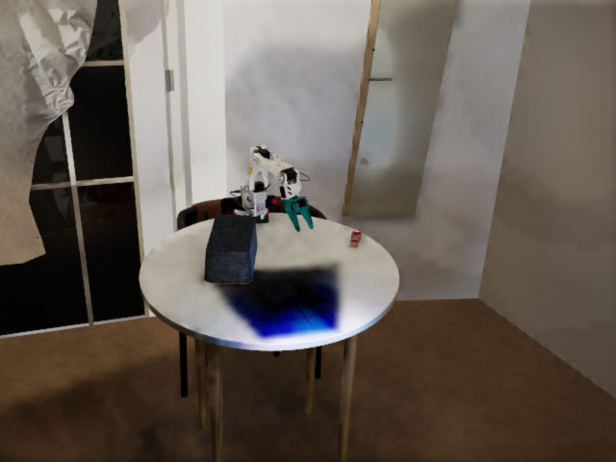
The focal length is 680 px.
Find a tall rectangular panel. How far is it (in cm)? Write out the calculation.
Position in the image: (387, 135)
Edges: (358, 102), (436, 113)
Span in the image = sqrt((436 - 358)^2 + (113 - 102)^2) = 79 px
Real span: about 32.7 cm
Distance from the camera = focal length * real span / span in the image = 680 * 32.7 / 79 = 281.5 cm
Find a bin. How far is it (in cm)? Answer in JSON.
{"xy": [227, 258], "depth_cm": 181.7}
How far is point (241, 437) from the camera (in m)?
2.35
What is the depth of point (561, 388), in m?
2.65
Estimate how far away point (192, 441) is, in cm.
232.4
